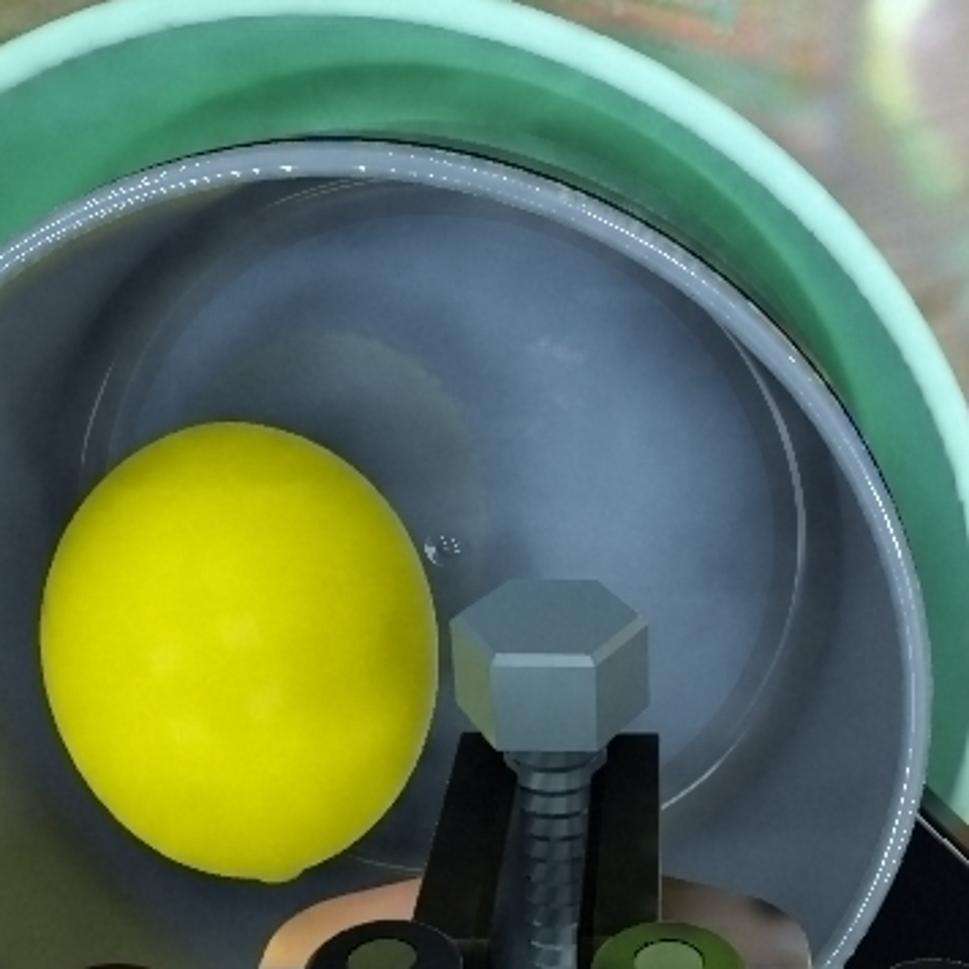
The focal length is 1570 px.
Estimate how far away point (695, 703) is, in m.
0.23
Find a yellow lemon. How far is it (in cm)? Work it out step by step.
Position in the image: (232, 556)
Edge pixels: (88, 495), (394, 801)
Size in pixels = sqrt((394 - 88)^2 + (801 - 495)^2) = 433 px
Physical size ≈ 5.3 cm
Distance = focal length * physical size / size in pixels = 1570 * 5.3 / 433 = 19.2 cm
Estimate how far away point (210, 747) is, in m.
0.18
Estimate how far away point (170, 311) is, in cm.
21.5
